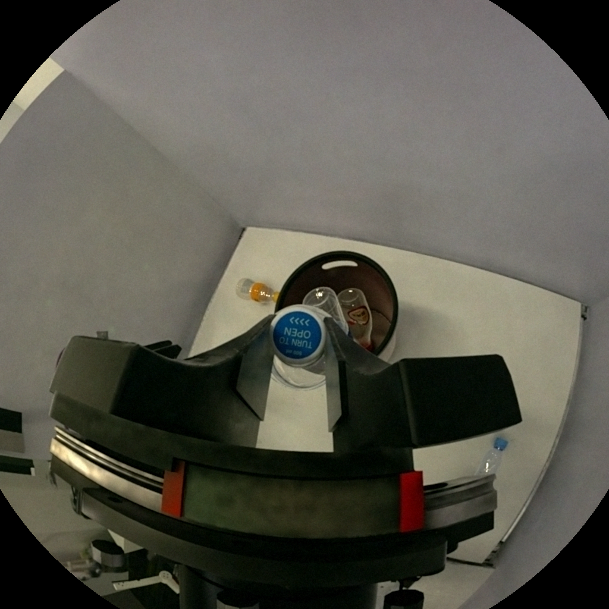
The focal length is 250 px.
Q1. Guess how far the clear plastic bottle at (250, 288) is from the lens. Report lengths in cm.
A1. 70.0 cm

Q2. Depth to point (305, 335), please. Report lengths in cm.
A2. 12.1 cm

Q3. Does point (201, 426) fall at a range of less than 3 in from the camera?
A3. Yes

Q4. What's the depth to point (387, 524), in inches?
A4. 0.7 in

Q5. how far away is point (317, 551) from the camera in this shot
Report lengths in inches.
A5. 0.7 in

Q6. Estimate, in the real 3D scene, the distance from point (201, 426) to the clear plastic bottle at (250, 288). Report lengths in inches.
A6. 26.2 in

